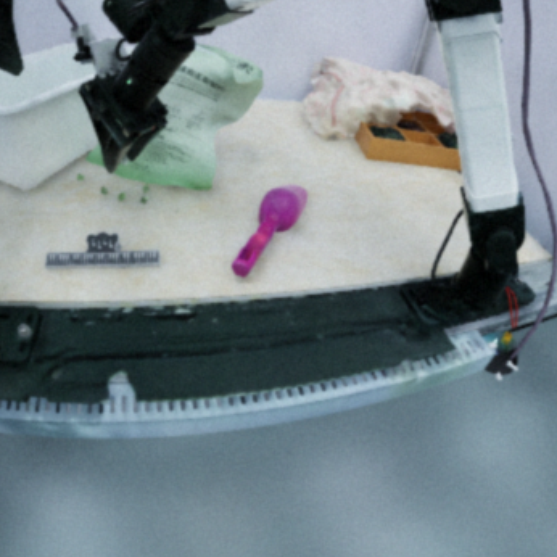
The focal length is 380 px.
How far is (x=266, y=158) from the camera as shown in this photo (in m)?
0.67

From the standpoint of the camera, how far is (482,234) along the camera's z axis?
1.144ft

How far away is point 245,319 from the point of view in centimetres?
39.7

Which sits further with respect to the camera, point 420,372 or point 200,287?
point 200,287

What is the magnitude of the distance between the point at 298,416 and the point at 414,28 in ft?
3.52

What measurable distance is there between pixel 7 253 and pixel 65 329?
16.6cm

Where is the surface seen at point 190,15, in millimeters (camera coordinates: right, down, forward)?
(-96, -238, 287)

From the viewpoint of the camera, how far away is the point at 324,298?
42.9cm

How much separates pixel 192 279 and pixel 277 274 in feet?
0.33

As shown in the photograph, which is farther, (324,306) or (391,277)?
(391,277)

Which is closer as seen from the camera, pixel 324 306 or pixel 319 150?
pixel 324 306

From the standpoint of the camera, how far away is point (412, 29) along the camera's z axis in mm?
875

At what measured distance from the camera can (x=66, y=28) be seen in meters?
0.72

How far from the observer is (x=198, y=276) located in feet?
1.42

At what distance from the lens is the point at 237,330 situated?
0.39m

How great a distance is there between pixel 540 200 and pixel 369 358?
0.55 meters

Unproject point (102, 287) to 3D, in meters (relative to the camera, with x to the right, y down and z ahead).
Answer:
(-0.202, 0.016, 0.401)
